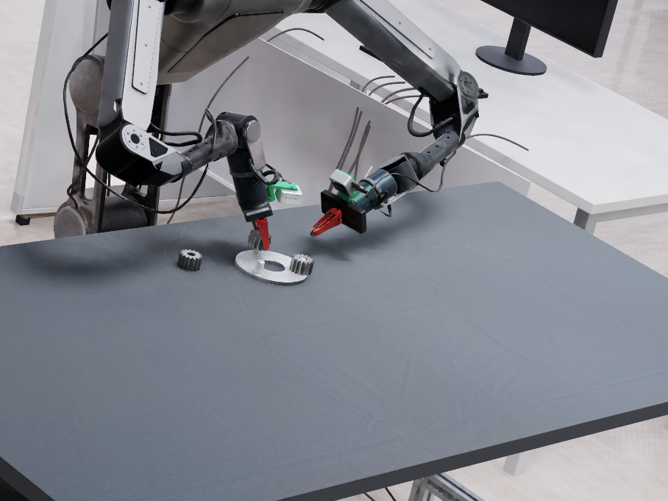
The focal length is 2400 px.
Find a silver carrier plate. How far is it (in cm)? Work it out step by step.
Location: (251, 265)
Endpoints: (235, 258), (307, 276)
Size in the image = sqrt((307 - 235)^2 + (276 - 258)^2) = 74 px
Real size: about 13.7 cm
Distance from the camera = focal length * real size / size in the image = 2400 * 13.7 / 74 = 444.3 cm
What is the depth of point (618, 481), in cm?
606.7
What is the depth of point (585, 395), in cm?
427.2
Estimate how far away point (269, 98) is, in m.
6.038
